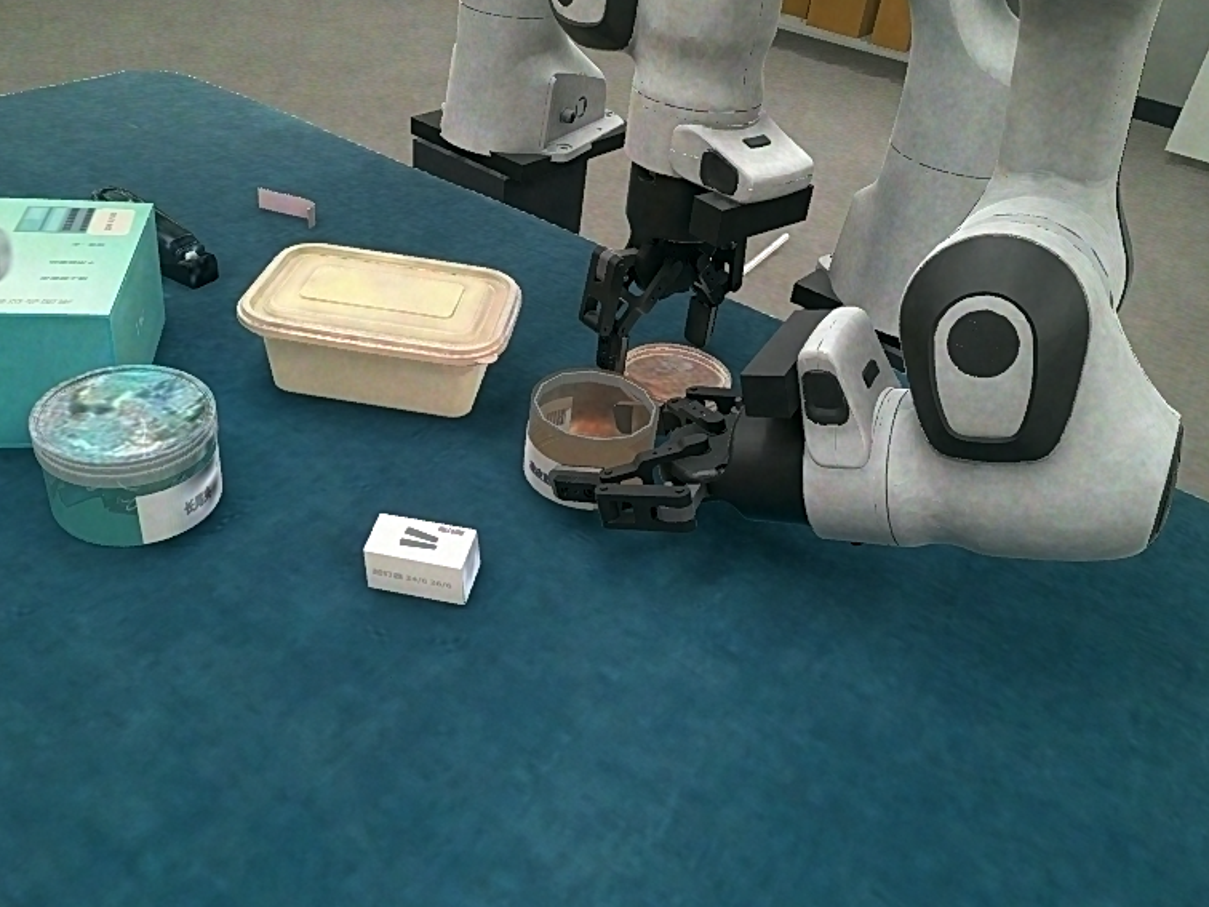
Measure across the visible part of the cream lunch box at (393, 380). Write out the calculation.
True size ≈ 14.6 cm
Endpoints: (270, 364), (477, 391)
Size in the image = √((477 − 270)² + (391 − 364)²) = 209 px
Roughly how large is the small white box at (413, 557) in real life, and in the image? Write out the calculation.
True size ≈ 6.7 cm
Endpoints: (364, 548), (478, 569)
Size in the image = √((478 − 364)² + (569 − 548)²) = 116 px
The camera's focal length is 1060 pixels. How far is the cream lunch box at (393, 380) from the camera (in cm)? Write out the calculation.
Distance = focal length × true size / size in the image = 1060 × 14.6 / 209 = 74.0 cm
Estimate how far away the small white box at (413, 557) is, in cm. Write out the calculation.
Distance = focal length × true size / size in the image = 1060 × 6.7 / 116 = 61.2 cm
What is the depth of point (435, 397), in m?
0.740
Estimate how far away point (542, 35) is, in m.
1.085
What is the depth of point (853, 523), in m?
0.579
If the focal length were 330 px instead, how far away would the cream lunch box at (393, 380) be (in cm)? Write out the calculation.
Distance = focal length × true size / size in the image = 330 × 14.6 / 209 = 23.1 cm
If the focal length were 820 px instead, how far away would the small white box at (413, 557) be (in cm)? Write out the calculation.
Distance = focal length × true size / size in the image = 820 × 6.7 / 116 = 47.4 cm
